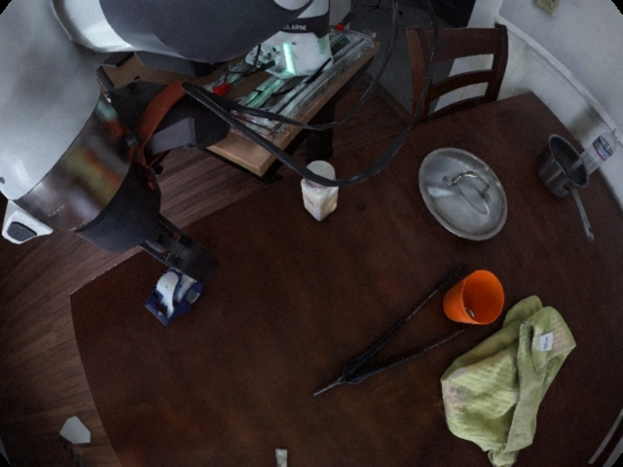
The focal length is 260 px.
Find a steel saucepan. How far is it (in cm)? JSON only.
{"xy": [558, 150], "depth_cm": 44.9}
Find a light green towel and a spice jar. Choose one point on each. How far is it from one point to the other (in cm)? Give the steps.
Light green towel: pixel (523, 363), depth ≈ 28.7 cm
Spice jar: pixel (326, 198), depth ≈ 38.4 cm
Offset in the image plane ≈ 41.1 cm
Depth offset = 38.4 - 28.7 = 9.7 cm
Straight-line distance = √(offset in the image plane² + depth offset²) = √(41.1² + 9.7²) = 42.2 cm
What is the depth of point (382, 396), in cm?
33.3
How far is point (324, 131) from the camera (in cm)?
69.3
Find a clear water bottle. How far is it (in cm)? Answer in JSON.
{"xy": [593, 158], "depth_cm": 39.5}
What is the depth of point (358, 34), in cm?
60.9
